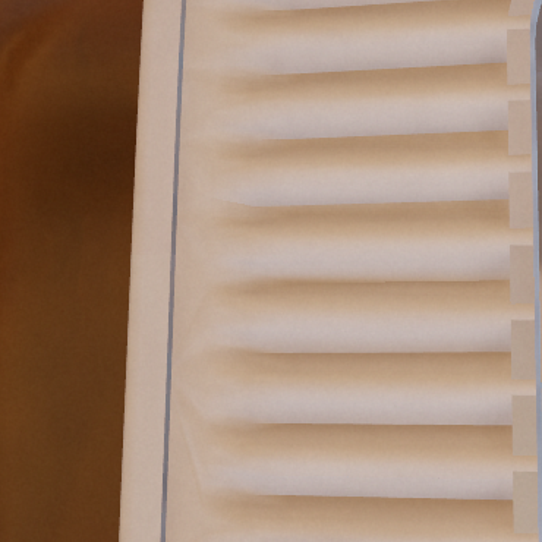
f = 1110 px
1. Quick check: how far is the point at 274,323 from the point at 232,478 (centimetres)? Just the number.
1.5
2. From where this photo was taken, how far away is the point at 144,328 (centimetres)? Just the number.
10.5
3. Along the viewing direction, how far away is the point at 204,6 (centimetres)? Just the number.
10.8
